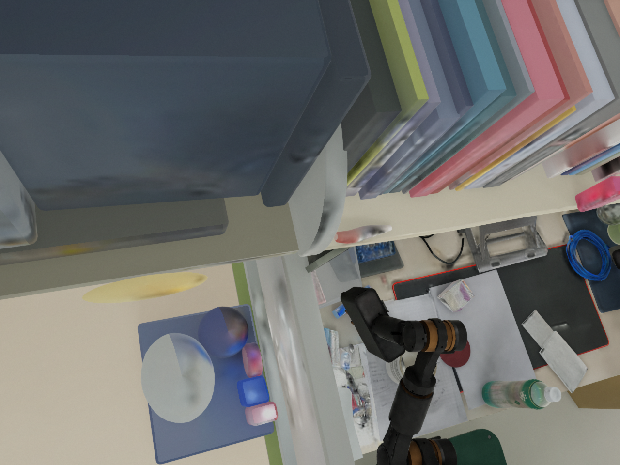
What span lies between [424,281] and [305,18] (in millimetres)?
967

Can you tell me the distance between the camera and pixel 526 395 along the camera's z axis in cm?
104.8

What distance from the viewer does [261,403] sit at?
874 mm

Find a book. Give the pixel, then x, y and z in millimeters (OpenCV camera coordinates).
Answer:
[596, 23], at (319, -233, 557)

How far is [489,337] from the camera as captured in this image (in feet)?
4.107

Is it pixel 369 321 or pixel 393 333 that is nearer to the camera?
pixel 393 333

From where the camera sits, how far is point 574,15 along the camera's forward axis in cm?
55.6

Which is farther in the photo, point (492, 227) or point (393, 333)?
point (492, 227)

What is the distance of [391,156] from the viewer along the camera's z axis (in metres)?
0.591

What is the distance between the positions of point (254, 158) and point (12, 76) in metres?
0.234

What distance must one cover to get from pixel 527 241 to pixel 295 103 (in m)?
1.147

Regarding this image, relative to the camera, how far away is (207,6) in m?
0.350

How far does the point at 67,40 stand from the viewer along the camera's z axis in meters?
0.313

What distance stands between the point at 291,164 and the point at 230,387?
526 mm

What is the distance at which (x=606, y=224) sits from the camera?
1480 mm

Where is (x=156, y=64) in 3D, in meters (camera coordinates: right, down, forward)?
(-0.101, -0.111, 0.330)

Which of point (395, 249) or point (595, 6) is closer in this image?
point (595, 6)

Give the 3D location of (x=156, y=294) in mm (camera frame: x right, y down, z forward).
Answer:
(-178, 72, 580)
